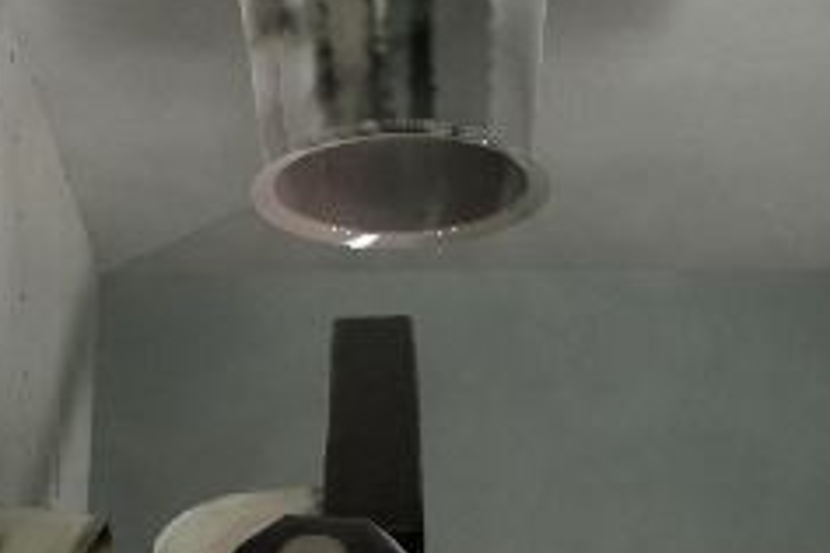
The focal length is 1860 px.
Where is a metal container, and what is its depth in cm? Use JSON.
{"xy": [362, 124], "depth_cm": 32.0}
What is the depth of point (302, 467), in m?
0.549
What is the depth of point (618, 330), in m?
0.572
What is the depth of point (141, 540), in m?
0.539
